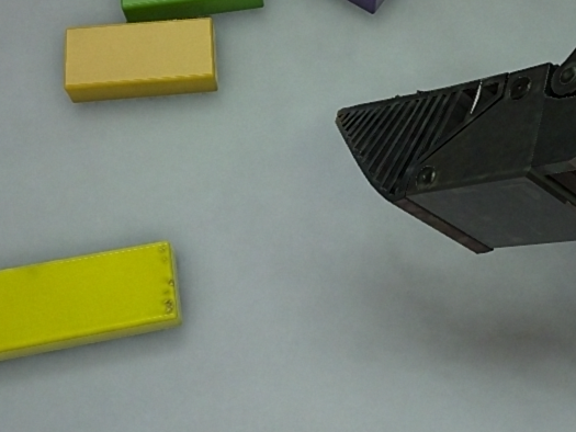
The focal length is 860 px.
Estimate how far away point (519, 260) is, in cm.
35.3
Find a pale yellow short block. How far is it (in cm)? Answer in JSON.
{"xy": [166, 68], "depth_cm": 35.9}
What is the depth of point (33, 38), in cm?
37.6
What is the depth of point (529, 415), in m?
0.327
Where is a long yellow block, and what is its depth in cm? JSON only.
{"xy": [128, 276], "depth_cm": 32.1}
